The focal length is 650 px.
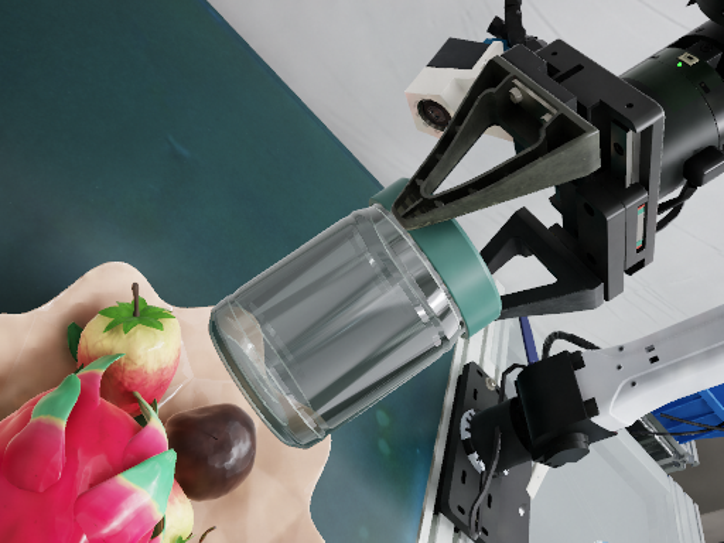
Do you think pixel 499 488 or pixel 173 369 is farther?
pixel 499 488

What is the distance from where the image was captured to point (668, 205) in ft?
0.94

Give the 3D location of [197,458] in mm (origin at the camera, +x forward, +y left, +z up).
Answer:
(379, 96, -109)

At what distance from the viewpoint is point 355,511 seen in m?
0.53

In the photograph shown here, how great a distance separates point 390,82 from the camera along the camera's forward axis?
31.69 inches

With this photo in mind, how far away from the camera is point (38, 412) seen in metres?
0.29

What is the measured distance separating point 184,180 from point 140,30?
17.0 cm

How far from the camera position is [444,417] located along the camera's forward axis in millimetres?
685

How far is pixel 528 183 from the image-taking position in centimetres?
24.1

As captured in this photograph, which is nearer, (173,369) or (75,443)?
(75,443)

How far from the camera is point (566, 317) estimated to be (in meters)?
0.95

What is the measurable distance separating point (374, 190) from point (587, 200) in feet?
1.78

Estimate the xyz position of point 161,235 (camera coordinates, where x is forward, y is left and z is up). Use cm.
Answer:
(52.2, 16.0, 2.9)

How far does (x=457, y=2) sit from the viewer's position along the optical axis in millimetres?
730

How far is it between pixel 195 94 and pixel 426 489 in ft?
1.45

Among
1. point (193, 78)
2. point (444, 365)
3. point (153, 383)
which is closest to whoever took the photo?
point (153, 383)

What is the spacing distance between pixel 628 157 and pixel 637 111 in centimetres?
2.3

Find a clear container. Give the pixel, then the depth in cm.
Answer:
[389, 323], 25.2 cm
